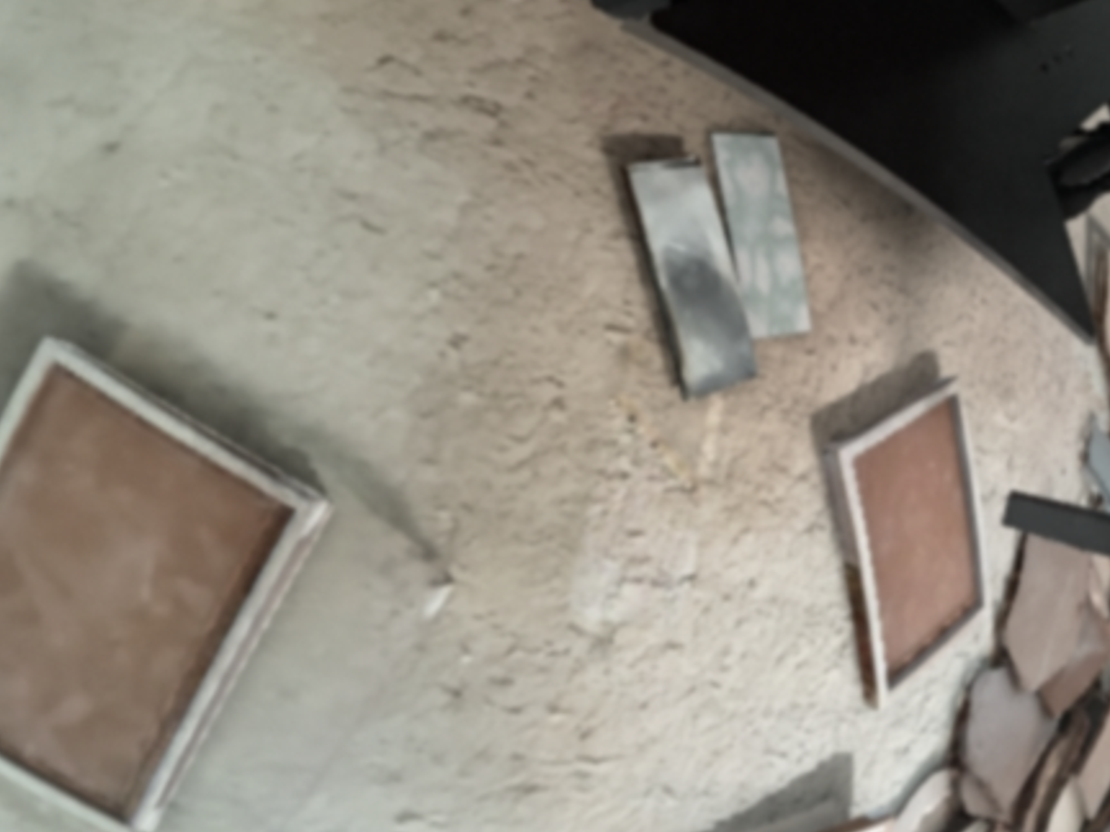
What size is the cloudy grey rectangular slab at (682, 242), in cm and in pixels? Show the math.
Actual size ~ 12.4 cm
Edge pixels: (659, 157), (723, 391)
Apparent size = sqrt((723 - 659)**2 + (391 - 157)**2) = 243 px
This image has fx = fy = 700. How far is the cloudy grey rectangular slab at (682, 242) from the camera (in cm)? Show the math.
Distance from the camera = focal length * actual size / apparent size = 700 * 12.4 / 243 = 35.7 cm
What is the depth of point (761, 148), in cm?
36.4
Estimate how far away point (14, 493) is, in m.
0.24
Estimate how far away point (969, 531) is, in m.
0.41
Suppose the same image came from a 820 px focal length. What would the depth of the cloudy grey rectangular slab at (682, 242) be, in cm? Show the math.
Distance from the camera = focal length * actual size / apparent size = 820 * 12.4 / 243 = 41.8 cm
